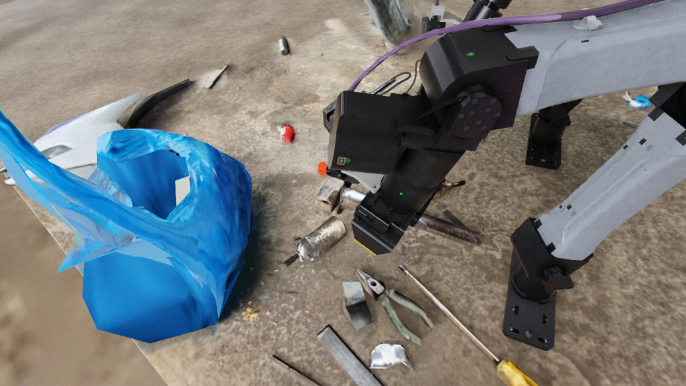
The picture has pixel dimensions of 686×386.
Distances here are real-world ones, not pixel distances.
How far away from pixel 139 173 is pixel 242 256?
0.841ft

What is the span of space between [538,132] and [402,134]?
633 millimetres

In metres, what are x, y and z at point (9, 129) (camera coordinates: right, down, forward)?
(-0.286, -0.055, 0.283)

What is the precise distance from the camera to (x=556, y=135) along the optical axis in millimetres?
757

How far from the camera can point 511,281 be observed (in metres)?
0.558

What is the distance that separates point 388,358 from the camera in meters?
0.509

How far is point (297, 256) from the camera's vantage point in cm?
62.3

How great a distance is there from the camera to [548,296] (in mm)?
521

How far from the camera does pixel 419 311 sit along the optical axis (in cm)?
54.6

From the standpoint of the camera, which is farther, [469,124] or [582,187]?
[582,187]

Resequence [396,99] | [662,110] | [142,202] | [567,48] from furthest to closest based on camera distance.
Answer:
[142,202] → [662,110] → [396,99] → [567,48]

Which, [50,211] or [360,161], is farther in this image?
[50,211]

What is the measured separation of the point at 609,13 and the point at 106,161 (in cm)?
66.6

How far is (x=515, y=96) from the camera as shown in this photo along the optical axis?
0.251 m

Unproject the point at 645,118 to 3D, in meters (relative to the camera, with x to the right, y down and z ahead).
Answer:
(0.312, -0.076, 0.340)

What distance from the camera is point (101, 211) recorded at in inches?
13.00

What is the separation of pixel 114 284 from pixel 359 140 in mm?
412
